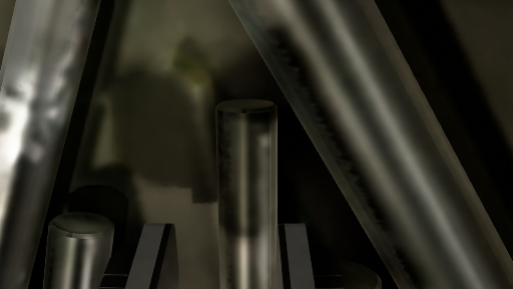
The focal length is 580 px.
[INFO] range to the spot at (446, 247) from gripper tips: 2 inches
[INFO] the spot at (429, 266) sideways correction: right 2 inches
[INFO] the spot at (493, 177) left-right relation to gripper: right
